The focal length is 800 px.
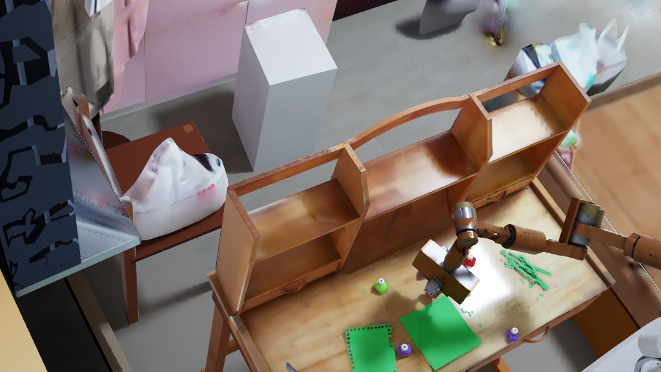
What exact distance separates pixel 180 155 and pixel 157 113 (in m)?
1.116

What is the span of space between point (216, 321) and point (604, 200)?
138.4 cm

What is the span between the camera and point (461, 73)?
358.6 centimetres

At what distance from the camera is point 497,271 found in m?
2.169

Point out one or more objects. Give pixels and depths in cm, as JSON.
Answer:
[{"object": "green sheet", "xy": [428, 326], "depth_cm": 204.6}, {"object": "white bag", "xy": [175, 191], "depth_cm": 216.5}, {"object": "hutch drawer", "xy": [270, 296], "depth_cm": 198.2}]

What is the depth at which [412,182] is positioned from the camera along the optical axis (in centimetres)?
195.6

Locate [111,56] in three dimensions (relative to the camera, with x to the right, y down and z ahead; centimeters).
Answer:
(-66.5, -39.3, 243.5)

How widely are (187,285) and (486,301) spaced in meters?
1.157

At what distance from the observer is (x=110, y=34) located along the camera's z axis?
2353mm

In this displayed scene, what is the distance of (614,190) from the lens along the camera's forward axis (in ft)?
9.018

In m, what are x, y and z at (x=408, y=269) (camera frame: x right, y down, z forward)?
(0.206, 0.221, 2.123)

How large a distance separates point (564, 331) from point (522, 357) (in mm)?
212

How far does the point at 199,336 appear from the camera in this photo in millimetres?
2735

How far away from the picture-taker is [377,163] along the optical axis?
1965 millimetres

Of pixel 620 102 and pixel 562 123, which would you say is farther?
pixel 620 102

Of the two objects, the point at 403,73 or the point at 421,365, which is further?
the point at 403,73

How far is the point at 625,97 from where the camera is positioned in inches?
118.33

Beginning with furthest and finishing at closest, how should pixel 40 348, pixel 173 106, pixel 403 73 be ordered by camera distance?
1. pixel 403 73
2. pixel 173 106
3. pixel 40 348
